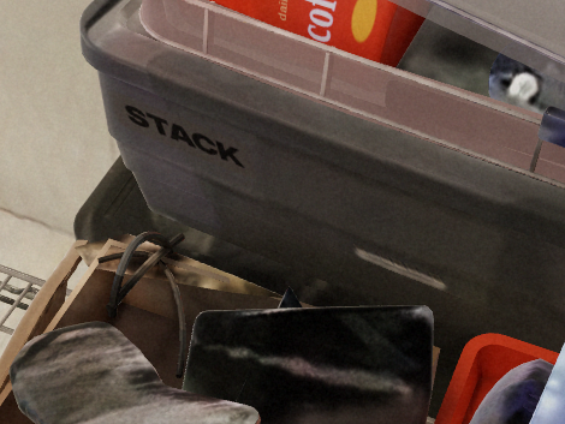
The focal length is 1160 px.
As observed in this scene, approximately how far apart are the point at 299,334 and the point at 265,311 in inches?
0.95

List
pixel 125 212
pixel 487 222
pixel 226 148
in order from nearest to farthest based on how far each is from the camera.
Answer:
pixel 487 222 → pixel 226 148 → pixel 125 212

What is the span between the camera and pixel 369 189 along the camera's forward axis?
36.03 inches

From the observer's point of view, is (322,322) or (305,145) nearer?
(322,322)

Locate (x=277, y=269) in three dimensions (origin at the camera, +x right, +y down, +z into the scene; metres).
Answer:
(-0.005, 0.056, 1.121)

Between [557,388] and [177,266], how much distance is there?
16.92 inches

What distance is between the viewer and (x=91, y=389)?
0.574m

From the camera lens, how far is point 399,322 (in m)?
0.611

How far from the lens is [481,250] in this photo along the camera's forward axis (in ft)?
2.984

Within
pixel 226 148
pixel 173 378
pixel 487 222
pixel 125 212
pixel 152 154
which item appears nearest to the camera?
pixel 173 378

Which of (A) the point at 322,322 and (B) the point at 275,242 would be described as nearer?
(A) the point at 322,322

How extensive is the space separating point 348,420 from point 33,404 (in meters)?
0.160

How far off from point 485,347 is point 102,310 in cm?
23.8

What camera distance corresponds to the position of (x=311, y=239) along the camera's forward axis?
101.6 cm

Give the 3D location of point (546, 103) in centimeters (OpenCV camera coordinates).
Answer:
(19.0, -7.8, 83.6)

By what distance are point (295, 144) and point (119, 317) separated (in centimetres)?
23.1

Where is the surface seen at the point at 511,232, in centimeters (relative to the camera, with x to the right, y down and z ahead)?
(17.3, 1.5, 87.7)

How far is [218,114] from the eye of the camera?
91.7 centimetres

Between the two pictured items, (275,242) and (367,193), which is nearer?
(367,193)

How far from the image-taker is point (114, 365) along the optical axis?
588 mm

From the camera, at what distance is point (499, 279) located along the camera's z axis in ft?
3.040

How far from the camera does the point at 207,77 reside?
2.993 feet

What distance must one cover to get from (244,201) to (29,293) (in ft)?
0.660
